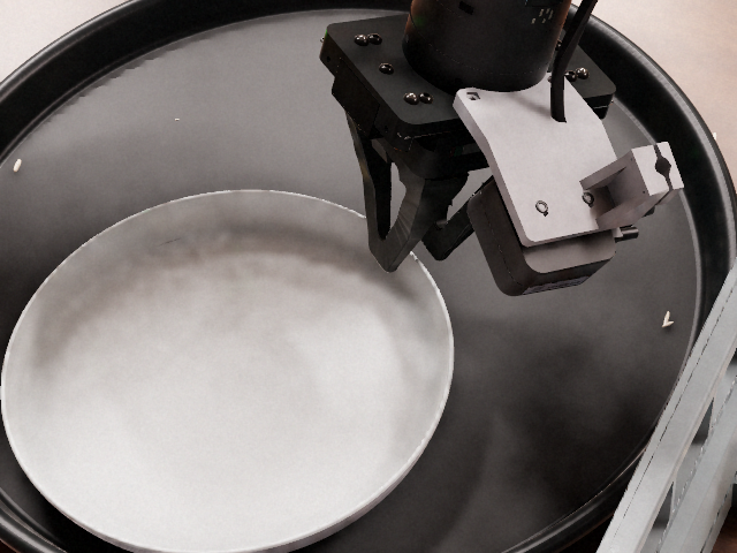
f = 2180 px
Q: How far is pixel (593, 0) from where the picture was taken in cm?
A: Somewhere near 79.7 centimetres.
Q: Camera-to-pixel (199, 281) range in cm?
A: Pixel (199, 281) sits about 93.5 centimetres away.
Q: How much distance separates the camera from the light grey plate located at (203, 365) in cm?
A: Looks like 90.7 centimetres.
Q: What's the distance to pixel (571, 221) from the camera position in cm?
A: It's about 79.3 centimetres away.
Q: If you measured straight from the light grey plate located at (203, 365) to pixel (668, 317) with a ruler, what would you get in cm?
A: Straight line: 19.4 centimetres.
Q: What's the z-distance of pixel (668, 317) from the camera in cm?
A: 90.3 centimetres or so.
